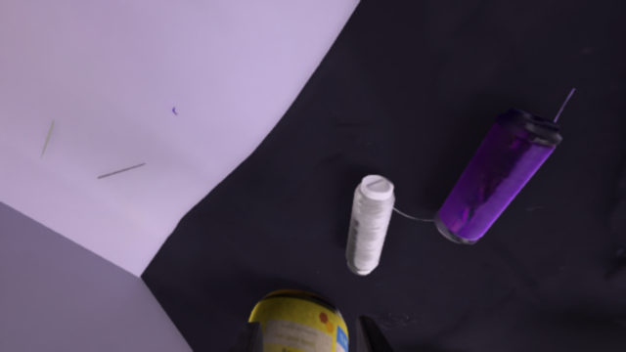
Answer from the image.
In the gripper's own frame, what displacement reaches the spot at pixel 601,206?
Right: 0.129 m, then up: 0.030 m, then forward: 0.032 m.
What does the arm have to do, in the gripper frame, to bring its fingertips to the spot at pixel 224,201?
Left: 0.050 m, then up: 0.012 m, then forward: 0.074 m.
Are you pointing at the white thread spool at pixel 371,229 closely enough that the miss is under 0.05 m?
Yes.
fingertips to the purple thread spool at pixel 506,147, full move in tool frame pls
Right: 0.069 m, then up: 0.061 m, then forward: 0.021 m.
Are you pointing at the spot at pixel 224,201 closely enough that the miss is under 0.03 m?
No.
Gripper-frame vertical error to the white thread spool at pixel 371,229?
Up: 0.017 m.
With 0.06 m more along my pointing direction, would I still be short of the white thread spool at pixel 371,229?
No.
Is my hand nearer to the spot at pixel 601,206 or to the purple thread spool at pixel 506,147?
The purple thread spool at pixel 506,147.
